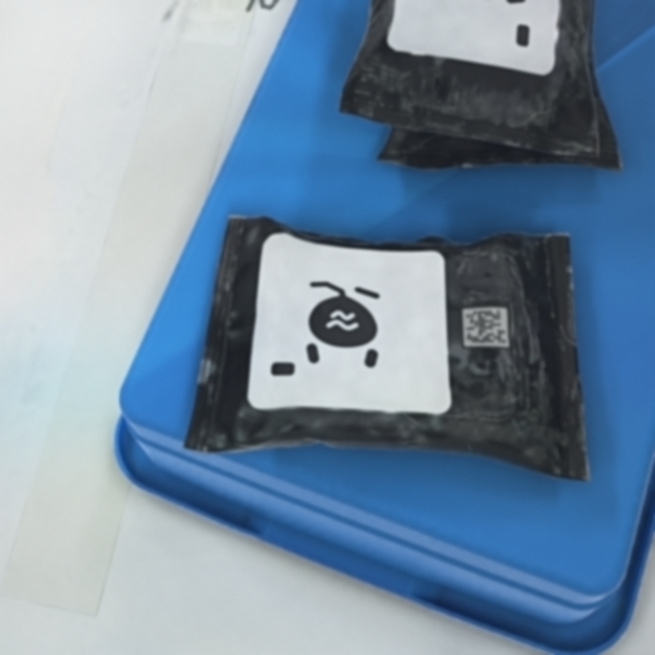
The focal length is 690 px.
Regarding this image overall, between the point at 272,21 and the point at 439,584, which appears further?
the point at 272,21

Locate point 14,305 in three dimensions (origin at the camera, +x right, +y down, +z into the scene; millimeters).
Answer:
(-166, -12, 363)

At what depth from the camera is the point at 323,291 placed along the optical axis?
0.23 metres

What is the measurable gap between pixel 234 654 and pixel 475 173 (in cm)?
22.9

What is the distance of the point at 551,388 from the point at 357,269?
0.07 m

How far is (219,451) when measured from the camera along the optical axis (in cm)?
22.0

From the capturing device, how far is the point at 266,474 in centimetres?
24.9

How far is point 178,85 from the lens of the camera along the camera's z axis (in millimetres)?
394

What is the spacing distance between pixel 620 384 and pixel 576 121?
0.09 metres

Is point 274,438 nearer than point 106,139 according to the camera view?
Yes

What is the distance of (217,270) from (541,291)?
113mm

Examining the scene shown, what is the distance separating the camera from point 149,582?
314 millimetres

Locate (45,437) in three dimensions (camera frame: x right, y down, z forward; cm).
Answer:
(-14.0, 5.5, 34.0)

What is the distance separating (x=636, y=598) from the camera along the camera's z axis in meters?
0.28

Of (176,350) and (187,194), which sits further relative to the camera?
(187,194)

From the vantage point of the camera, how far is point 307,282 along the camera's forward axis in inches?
9.05

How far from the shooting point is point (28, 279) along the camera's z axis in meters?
0.37

